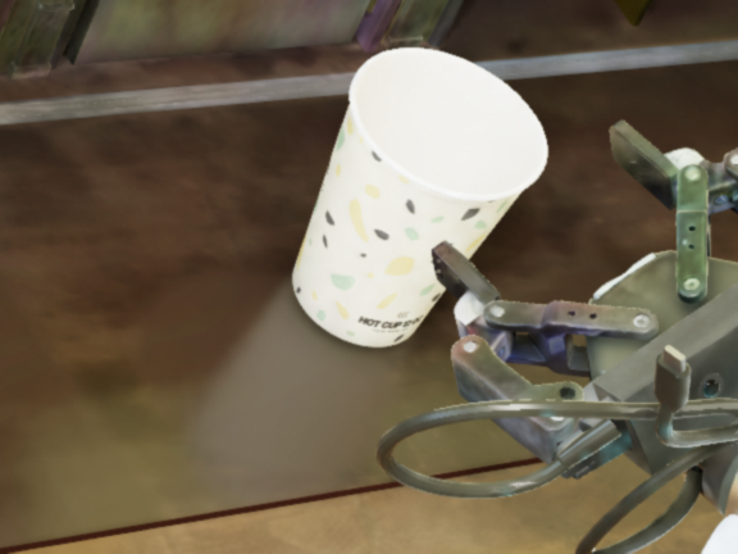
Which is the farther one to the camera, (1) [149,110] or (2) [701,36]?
(2) [701,36]

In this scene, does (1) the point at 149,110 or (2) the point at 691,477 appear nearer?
(2) the point at 691,477

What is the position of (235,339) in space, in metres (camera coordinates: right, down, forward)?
(-0.057, 0.027, 1.412)

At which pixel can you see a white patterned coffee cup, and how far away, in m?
[417, 117], 1.433 m

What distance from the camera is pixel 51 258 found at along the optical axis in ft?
4.61

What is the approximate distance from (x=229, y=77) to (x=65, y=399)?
22.6 cm

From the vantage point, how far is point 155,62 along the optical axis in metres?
1.51

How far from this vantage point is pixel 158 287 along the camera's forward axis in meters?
1.42

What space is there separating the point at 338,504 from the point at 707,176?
8.12 inches

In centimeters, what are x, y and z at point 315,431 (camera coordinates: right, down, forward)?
(-2.2, 6.5, 139.2)

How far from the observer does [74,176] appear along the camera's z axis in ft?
4.74

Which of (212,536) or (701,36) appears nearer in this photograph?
(212,536)

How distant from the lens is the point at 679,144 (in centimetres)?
161.4

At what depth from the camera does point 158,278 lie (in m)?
1.42

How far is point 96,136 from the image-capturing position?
1.47 meters

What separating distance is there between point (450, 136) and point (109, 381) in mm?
189

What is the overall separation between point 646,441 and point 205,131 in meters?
0.40

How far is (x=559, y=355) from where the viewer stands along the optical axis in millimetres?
1289
